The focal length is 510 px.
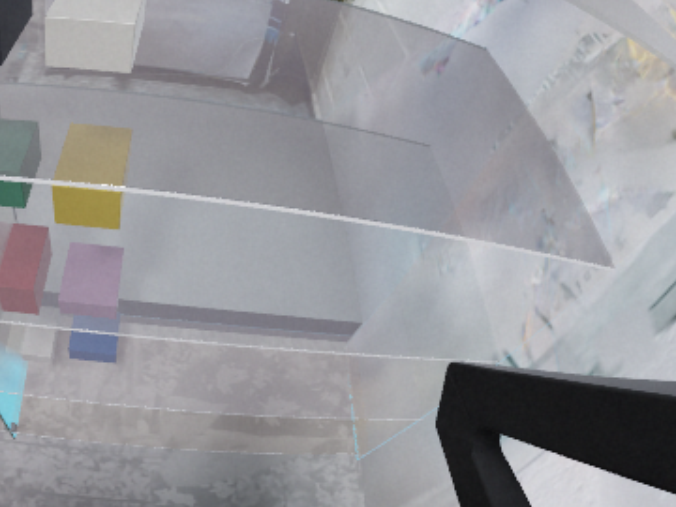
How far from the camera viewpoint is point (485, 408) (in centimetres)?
7.8

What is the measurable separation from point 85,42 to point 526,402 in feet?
1.67

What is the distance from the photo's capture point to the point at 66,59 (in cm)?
44.1

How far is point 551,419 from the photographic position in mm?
62

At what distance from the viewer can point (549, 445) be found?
0.06 metres

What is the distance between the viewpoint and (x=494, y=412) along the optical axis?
0.07m

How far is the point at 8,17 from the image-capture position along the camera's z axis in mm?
409

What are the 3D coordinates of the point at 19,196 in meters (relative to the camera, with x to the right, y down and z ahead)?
(-0.423, -0.085, 0.589)

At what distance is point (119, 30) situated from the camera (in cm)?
43.2

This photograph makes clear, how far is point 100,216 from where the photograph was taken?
0.62m

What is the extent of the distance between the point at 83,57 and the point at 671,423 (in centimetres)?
53.8

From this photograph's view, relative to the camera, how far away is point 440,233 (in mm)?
487

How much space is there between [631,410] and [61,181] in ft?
1.33

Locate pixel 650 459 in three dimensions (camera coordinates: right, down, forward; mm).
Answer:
(35, 20, 45)

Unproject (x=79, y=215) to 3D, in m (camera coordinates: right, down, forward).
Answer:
(-0.337, -0.055, 0.610)
